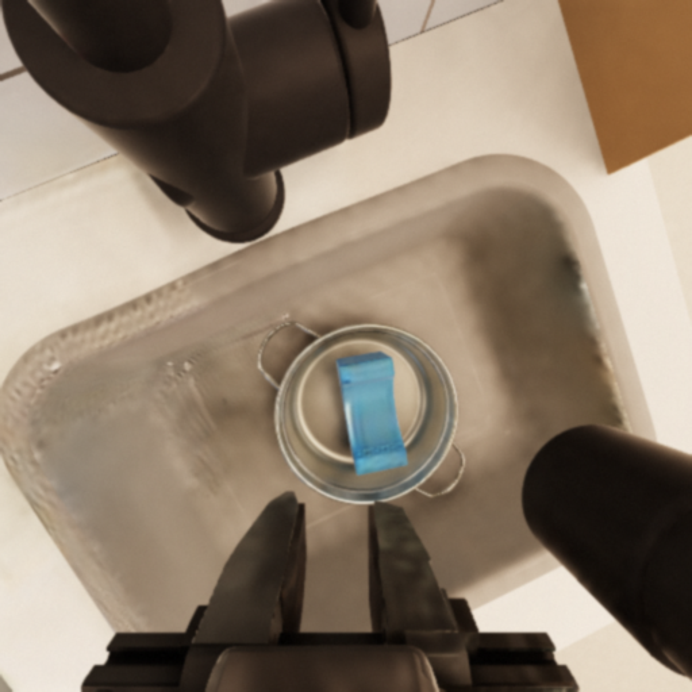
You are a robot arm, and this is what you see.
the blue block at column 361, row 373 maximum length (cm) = 6
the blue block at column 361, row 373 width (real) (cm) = 3
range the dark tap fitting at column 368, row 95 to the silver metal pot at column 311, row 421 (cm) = 16
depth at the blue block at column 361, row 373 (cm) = 16
